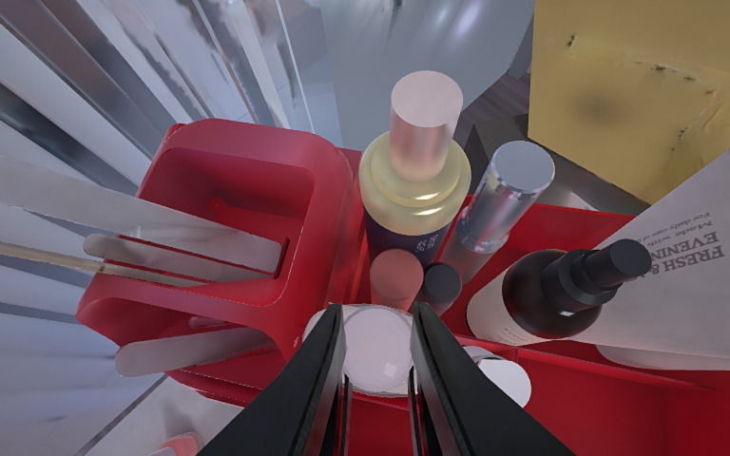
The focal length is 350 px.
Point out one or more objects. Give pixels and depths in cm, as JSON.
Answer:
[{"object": "dark bottle", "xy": [522, 305], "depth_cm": 16.2}, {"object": "long white spatula", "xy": [101, 210], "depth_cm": 17.0}]

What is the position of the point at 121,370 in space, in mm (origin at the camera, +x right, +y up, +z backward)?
(-139, -82, -202)

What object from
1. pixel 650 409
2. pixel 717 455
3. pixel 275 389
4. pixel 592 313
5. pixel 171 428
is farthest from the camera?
pixel 171 428

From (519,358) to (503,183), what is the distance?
0.167 meters

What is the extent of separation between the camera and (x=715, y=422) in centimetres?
19.7

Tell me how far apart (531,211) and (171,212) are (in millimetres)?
208

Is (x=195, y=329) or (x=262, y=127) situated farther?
(x=195, y=329)

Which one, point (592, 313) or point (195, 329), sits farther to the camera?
point (195, 329)

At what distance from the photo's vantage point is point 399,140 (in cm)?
11.6

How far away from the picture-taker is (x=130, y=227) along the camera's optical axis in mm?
177

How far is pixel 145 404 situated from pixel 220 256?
11.22 inches

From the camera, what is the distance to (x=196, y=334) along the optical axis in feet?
0.731

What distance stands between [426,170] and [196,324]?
0.206 metres

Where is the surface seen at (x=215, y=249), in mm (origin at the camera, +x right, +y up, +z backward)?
(-85, -12, -202)

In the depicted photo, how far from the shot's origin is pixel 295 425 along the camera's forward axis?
0.051 metres

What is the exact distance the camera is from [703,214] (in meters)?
0.133

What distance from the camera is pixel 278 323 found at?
6.20 inches

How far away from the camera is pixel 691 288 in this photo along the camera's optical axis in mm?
135
